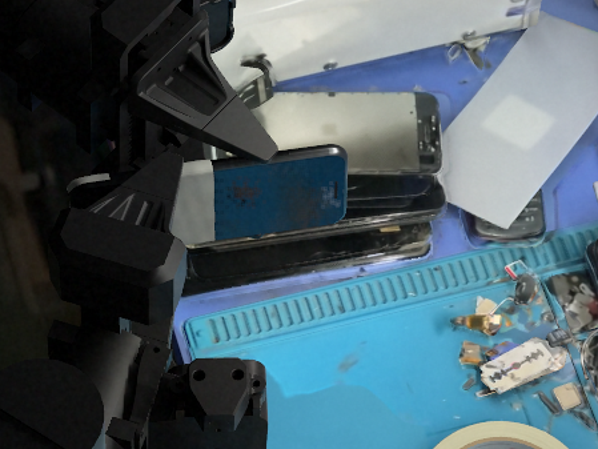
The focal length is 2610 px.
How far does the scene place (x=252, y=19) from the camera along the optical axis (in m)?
1.58

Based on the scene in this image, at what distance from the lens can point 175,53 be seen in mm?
1288

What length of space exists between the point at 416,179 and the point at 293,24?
121 mm

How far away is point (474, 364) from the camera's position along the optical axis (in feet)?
5.10

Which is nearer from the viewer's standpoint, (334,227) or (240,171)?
(240,171)

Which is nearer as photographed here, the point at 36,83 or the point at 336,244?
the point at 36,83

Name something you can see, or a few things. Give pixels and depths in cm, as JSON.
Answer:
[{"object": "white sheet", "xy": [496, 124], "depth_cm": 163.7}, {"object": "smartphone", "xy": [221, 192], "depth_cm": 131.0}]

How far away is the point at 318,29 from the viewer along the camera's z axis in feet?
5.27

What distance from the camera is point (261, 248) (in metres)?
1.58

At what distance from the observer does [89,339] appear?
124.3 cm

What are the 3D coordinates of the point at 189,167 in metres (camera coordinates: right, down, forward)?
(-0.054, -0.028, 1.291)

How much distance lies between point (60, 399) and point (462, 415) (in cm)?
44.8

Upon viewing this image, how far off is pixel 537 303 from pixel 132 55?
381 millimetres

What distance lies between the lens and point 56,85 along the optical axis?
1.34m

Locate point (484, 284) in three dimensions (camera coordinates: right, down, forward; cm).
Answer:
(11.2, 3.6, 158.5)

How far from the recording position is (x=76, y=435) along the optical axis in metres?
1.13

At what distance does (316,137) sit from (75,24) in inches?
12.07

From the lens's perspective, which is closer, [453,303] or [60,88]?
[60,88]
